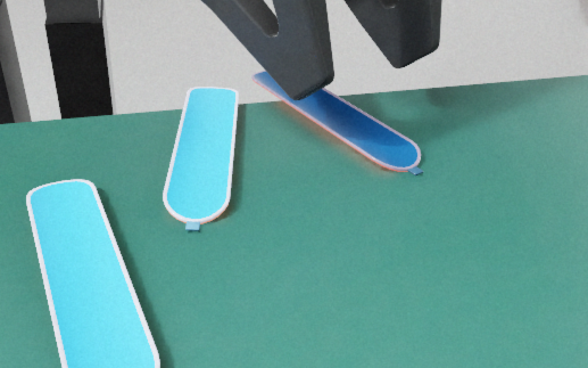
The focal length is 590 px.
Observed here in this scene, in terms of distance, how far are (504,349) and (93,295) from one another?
0.233 ft

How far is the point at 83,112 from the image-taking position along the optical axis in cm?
56.4

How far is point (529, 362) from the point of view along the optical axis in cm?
9.9

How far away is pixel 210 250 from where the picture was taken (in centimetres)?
11.4

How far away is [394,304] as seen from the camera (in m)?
0.107

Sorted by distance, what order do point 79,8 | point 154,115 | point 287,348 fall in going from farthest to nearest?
point 79,8 > point 154,115 > point 287,348

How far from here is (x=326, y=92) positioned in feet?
0.556

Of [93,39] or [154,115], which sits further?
[93,39]

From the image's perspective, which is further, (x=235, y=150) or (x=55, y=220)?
(x=235, y=150)

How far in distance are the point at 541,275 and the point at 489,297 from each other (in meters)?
0.014

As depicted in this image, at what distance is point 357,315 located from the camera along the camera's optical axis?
104 mm

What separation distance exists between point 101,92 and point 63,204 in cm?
46.7

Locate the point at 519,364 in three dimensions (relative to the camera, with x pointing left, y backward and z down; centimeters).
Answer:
(-3.7, -9.8, 3.0)

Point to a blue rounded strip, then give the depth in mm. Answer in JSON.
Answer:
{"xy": [342, 113], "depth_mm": 162}

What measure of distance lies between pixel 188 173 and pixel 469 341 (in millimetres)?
69

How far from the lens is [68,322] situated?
9.4cm

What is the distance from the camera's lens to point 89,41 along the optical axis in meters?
0.527

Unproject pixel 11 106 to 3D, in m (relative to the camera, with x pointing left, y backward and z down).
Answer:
(0.270, -0.546, -0.074)
